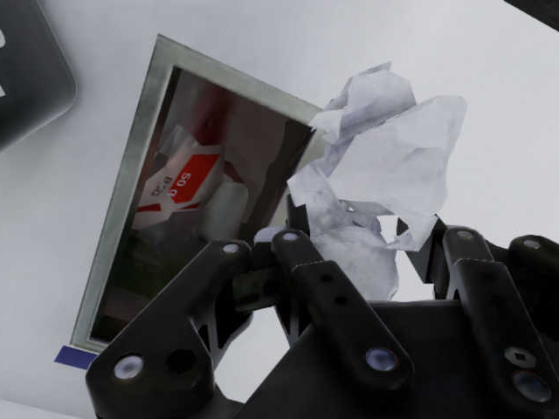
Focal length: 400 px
### Does the surface at x=477, y=54 fall at a range of less than 20 cm from the camera? True or false?
false

### Tell me the distance from the camera to the surface at x=511, y=250.
12 cm

### Estimate how far the surface at x=5, y=69 lies from the surface at x=477, y=54 in the physical scene.
34 cm

